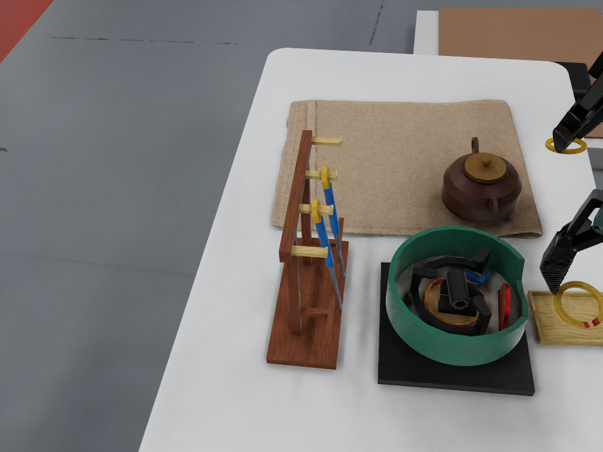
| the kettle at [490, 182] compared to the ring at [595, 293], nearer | ring |
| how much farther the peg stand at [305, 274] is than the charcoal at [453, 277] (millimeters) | 120 |
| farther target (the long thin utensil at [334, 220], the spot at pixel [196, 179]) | spot at pixel [196, 179] |
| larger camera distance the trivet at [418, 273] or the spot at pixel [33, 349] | spot at pixel [33, 349] |
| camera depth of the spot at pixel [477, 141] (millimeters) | 976 |
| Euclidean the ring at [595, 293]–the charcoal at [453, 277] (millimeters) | 159 |
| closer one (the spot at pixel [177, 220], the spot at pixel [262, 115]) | spot at pixel [262, 115] |
